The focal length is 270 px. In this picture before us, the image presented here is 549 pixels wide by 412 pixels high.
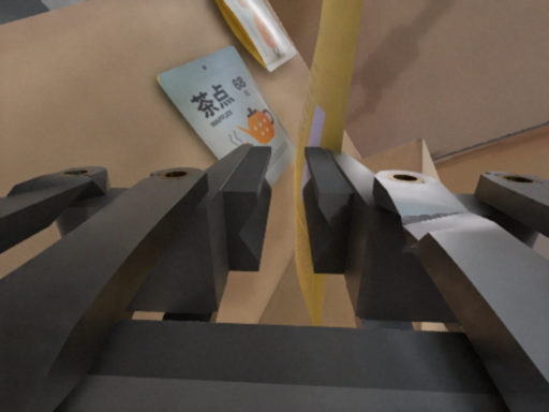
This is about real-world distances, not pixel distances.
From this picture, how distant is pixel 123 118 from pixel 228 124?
4.75 inches

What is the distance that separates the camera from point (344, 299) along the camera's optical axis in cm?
27.4

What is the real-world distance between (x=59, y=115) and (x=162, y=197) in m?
0.249

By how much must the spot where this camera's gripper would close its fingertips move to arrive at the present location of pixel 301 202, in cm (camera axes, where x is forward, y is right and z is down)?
(2.9, 0.9, 1.2)

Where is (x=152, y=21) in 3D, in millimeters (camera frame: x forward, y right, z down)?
(312, -143, -216)

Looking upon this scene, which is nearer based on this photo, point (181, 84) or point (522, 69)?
point (181, 84)

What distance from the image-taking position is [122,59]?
27.1 cm

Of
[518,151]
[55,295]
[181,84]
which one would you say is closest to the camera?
[55,295]

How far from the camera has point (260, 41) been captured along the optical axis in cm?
42.9

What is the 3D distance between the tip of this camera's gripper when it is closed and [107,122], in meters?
0.216

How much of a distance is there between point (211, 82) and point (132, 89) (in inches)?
4.10

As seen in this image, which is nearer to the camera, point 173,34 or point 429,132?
point 173,34

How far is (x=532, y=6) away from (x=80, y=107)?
99.6 centimetres

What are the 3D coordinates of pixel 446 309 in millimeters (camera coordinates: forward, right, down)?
(51, 33, 20)

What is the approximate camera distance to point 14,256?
0.577 ft

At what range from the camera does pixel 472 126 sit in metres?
0.871

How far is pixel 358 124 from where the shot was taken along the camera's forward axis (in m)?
0.997

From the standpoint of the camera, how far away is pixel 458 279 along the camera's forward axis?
0.075 feet

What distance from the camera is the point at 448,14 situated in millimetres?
714

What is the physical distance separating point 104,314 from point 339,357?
0.060 ft

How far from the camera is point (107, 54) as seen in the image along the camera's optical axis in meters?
0.260

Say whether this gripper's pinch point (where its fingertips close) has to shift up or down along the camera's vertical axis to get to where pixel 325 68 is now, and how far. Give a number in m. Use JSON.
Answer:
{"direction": "up", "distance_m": 0.041}

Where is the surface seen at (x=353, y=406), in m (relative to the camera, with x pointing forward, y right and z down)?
(0.017, 0.005, 0.013)

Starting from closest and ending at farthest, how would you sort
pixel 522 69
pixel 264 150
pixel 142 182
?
pixel 142 182, pixel 264 150, pixel 522 69

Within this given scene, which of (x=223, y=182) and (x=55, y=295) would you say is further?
(x=223, y=182)

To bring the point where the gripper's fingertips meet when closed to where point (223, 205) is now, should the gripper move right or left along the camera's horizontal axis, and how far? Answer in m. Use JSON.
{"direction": "left", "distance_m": 0.017}
